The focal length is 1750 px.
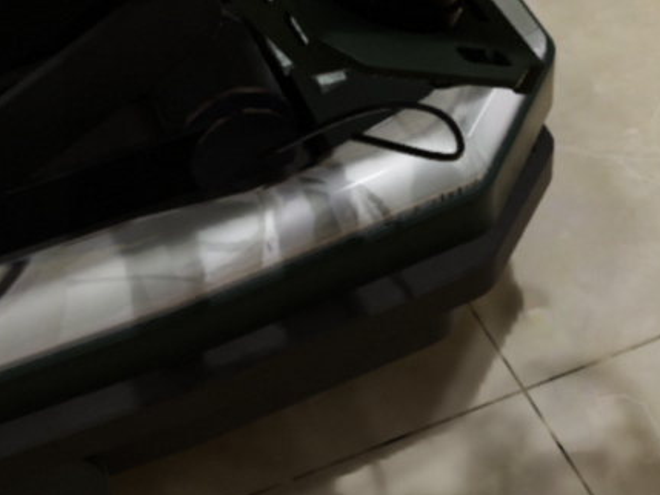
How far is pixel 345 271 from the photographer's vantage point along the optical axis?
126.9 cm

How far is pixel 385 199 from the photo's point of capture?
126.5 cm

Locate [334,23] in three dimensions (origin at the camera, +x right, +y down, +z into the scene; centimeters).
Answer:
(0.2, -11.7, 91.5)

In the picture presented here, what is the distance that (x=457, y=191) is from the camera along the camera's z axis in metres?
1.279

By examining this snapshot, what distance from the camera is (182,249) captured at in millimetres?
1238

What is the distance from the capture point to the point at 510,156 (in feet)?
4.287

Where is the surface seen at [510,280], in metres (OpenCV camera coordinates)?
(0.155, 0.029, 1.527)

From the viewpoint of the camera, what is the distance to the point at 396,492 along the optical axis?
1.385 m

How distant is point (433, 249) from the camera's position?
4.251ft

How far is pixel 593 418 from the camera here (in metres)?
1.414

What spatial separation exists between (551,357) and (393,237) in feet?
0.849

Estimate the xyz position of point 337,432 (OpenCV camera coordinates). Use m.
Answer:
(0.006, 0.152, 1.433)

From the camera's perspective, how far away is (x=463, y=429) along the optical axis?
1421 millimetres
